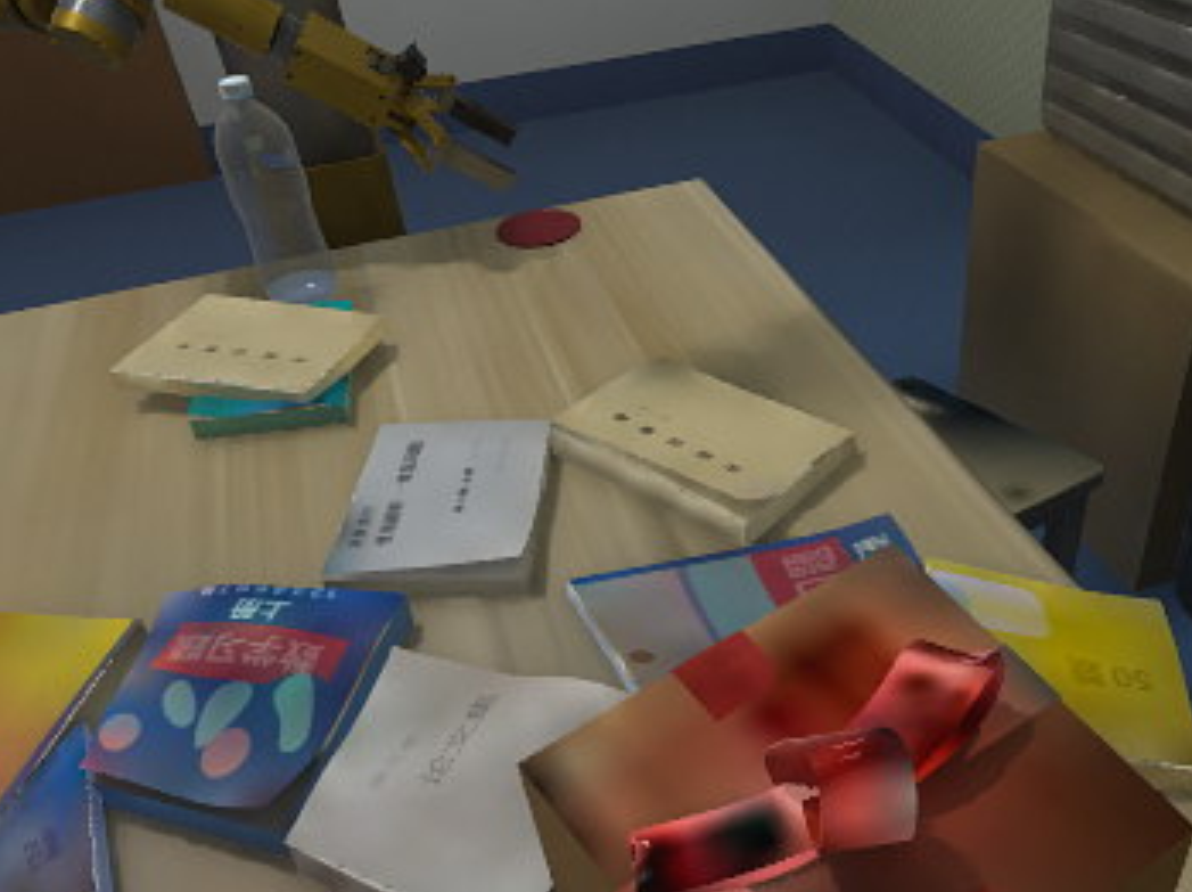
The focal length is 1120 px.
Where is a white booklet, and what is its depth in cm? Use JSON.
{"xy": [473, 473], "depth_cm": 81.9}
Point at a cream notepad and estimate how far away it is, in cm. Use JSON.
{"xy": [722, 456], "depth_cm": 80.2}
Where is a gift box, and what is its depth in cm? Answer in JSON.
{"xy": [824, 883], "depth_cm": 40.6}
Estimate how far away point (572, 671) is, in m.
0.684
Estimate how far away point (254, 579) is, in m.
0.775
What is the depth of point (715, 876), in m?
0.410
